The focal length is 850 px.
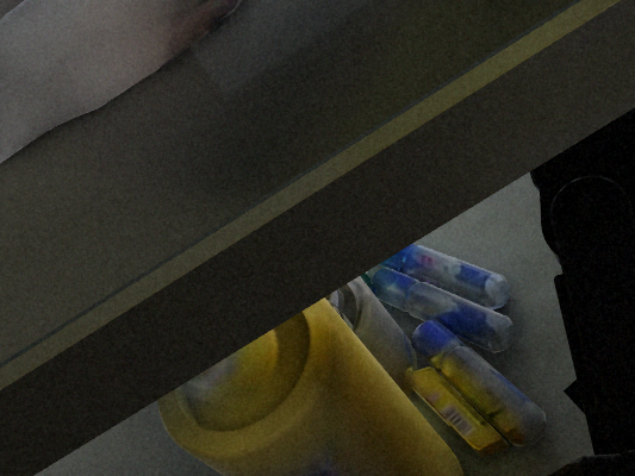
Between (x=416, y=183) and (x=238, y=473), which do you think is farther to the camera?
(x=238, y=473)

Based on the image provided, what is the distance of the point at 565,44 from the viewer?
11.14 inches

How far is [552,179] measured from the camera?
0.492 m

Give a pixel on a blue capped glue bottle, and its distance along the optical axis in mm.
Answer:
(477,382), 659 mm

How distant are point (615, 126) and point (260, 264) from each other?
27.4 centimetres

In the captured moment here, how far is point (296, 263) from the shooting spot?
311 millimetres

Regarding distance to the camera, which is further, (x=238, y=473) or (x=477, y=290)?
(x=477, y=290)

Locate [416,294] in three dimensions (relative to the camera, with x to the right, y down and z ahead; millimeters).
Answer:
(86, 49, 733)

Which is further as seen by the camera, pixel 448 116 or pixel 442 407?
pixel 442 407

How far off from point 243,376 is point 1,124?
0.205 meters

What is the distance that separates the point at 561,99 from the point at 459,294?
1.446 ft

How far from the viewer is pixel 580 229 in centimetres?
46.1

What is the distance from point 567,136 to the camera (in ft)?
1.027

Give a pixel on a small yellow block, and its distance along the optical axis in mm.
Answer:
(461, 415), 662 mm

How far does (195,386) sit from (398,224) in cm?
24.4

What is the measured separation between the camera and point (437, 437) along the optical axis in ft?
2.044

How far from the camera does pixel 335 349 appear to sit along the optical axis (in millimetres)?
470

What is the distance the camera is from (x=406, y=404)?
0.569 meters

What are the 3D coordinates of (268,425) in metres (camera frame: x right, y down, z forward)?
(-0.026, 0.101, 0.457)
